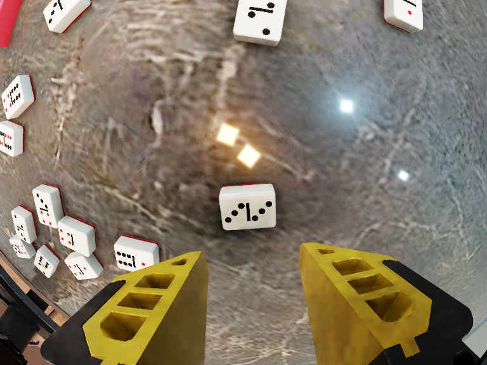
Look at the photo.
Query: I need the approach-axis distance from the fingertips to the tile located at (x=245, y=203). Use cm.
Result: 3.1 centimetres
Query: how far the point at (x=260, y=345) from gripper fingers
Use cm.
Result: 16.4 centimetres
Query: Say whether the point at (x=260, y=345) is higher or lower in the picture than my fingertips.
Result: Lower
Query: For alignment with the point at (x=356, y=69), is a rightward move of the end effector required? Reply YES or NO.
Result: YES
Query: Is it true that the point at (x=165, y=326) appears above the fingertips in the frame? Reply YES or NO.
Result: NO
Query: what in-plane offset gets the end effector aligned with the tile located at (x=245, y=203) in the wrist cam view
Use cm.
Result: Left by 0.3 centimetres; up by 0.7 centimetres
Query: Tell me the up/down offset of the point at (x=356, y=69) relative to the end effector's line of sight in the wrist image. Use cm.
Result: Up by 7.8 centimetres
